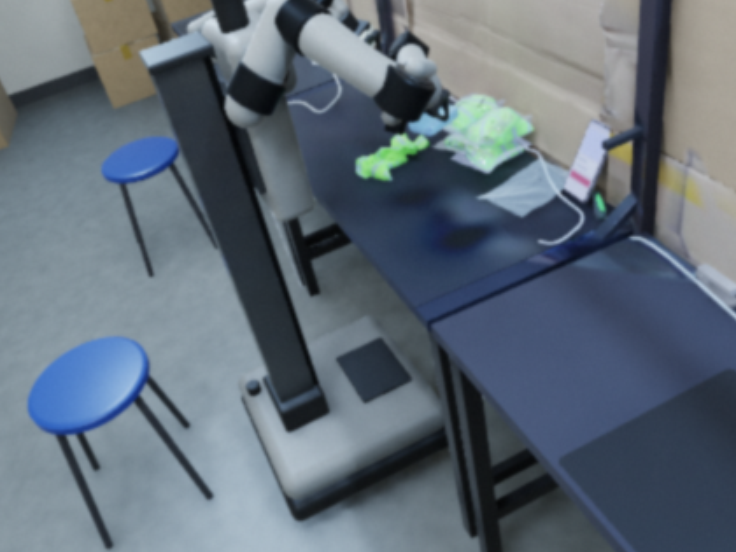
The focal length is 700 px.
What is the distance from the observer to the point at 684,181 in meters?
1.281

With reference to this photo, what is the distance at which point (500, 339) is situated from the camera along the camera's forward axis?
124.4cm

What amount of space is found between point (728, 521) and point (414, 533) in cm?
101.0

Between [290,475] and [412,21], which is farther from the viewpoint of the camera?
[412,21]

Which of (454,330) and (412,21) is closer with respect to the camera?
(454,330)

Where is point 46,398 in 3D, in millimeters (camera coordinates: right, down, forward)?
(-824, 313, 1764)

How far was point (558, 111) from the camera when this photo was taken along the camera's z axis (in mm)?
1595

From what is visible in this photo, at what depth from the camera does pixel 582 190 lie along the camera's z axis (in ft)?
4.902

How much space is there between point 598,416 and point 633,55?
24.67 inches

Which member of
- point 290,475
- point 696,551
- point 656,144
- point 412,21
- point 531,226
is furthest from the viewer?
point 412,21

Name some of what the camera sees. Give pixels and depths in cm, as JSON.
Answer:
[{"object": "phone", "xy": [577, 177], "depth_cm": 150.7}, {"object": "stool", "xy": [97, 386], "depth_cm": 176.8}, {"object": "filled bag", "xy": [502, 134], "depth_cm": 164.1}, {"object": "empty clear bag", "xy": [530, 193], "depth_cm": 154.3}]

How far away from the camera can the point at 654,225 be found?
4.582 feet

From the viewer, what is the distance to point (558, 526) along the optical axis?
176.4 centimetres

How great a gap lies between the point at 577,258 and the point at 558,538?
758 mm

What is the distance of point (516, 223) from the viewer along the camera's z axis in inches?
58.70

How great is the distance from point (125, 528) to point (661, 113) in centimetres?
172.3

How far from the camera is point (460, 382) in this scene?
131.9 cm

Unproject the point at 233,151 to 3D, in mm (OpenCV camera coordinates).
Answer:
(-275, -255, 1418)
